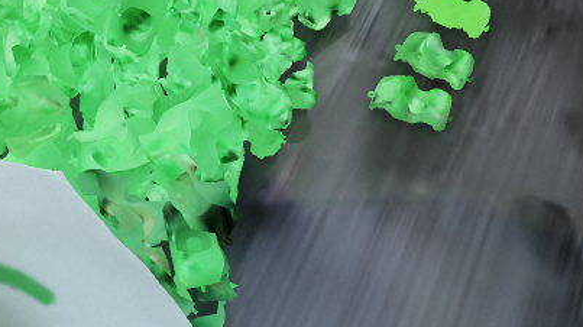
In three-dimensional space, how far apart are point (55,15) and point (239,103) in centimetres?

A straight line from point (55,15) to point (239,103) would be 14.0 cm long.

In three-dimensional space, how far apart are point (130,168) and point (275,60) in centimetres?

A straight line from point (130,168) to point (275,60) would be 13.3 cm long.

In three-dimensional space, how far apart are point (96,47) and point (78,167) in centimetres?

A straight line from point (96,47) to point (78,167) would be 7.8 cm long.

Given point (275,60) and point (224,109), return the one closer to the camera.

Between point (275,60) and point (224,109), the one that comes first in depth is point (224,109).

